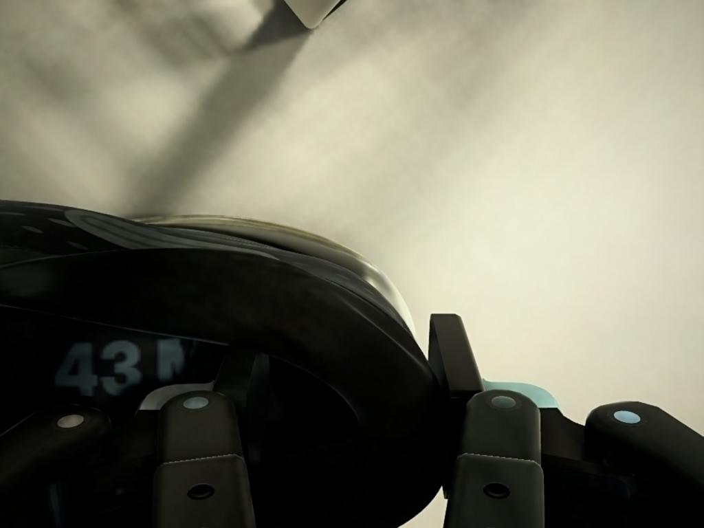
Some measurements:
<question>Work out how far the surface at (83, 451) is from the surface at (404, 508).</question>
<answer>58 mm</answer>
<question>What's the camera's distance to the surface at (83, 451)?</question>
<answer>120 mm</answer>
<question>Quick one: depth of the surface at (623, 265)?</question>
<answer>292 mm</answer>
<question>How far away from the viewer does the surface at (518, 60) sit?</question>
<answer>273 mm</answer>
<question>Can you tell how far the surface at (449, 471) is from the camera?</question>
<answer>143 mm</answer>
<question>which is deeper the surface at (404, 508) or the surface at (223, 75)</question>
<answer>the surface at (223, 75)</answer>
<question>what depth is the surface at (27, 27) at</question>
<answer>252 mm</answer>
